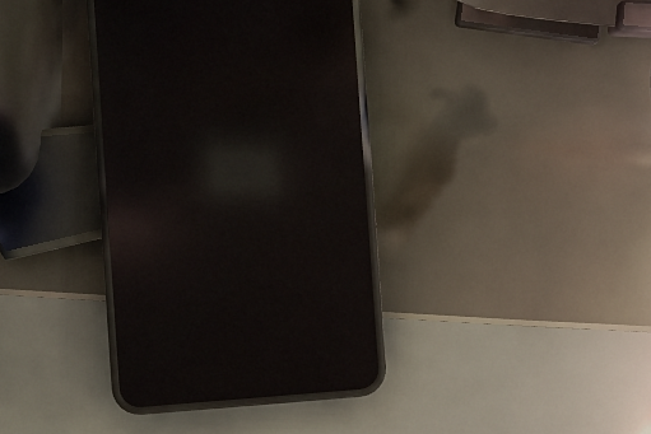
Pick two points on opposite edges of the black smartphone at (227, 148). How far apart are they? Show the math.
Physical size ≈ 7.5 cm
Opposite edges: (96, 157), (370, 139)
Size in the image = √((370 - 96)² + (157 - 139)²) = 275 px
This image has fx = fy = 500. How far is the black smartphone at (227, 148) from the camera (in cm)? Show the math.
Distance = focal length · physical size / size in the image = 500 · 7.5 / 275 = 13.6 cm
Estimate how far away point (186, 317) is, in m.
0.137
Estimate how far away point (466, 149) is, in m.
0.156
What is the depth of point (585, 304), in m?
0.159
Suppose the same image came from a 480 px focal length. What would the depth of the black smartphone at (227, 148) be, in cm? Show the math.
Distance = focal length · physical size / size in the image = 480 · 7.5 / 275 = 13.1 cm
